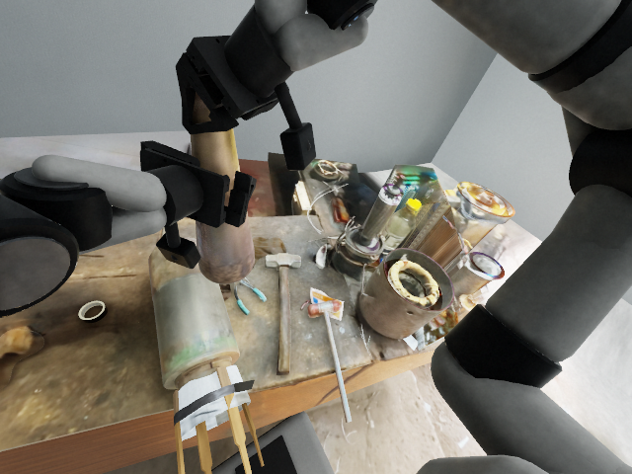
(1) please estimate depth for the point at (573, 95)
Roughly is fine.
Solution: Looking through the camera, the point at (573, 95) is about 19 centimetres away.
(2) Less than 50 centimetres between the lens and the brown cylindrical housing @ (425, 295)? Answer yes or no.
Solution: no
(3) Estimate, in the real 3D scene, the distance from the sledgehammer @ (276, 263) to the white cylindrical wrap @ (199, 418). Roughly is fine.
Solution: The sledgehammer @ (276, 263) and the white cylindrical wrap @ (199, 418) are 39 centimetres apart.
(4) Is the point at (594, 152) more in the foreground than the point at (454, 217)? Answer yes or no.
Solution: yes
(5) How far is the brown cylindrical housing @ (425, 295) to the point at (573, 95)? Roughly is fine.
Solution: Measured in 3D, the distance from the brown cylindrical housing @ (425, 295) to the point at (573, 95) is 52 centimetres.
(6) Distance from camera: which is greater, the white cylindrical wrap @ (199, 418) or the sledgehammer @ (276, 263)?
Solution: As for the white cylindrical wrap @ (199, 418) and the sledgehammer @ (276, 263), the farther away is the sledgehammer.
(7) Which of these is closer to the viewer: the point at (615, 201) or the point at (219, 419)?
Solution: Between the point at (615, 201) and the point at (219, 419), the one that comes first in depth is the point at (615, 201).
(8) Pick the farther one: the point at (539, 352) or the point at (538, 81).
Solution: Given the point at (539, 352) and the point at (538, 81), the farther one from the lens is the point at (539, 352).
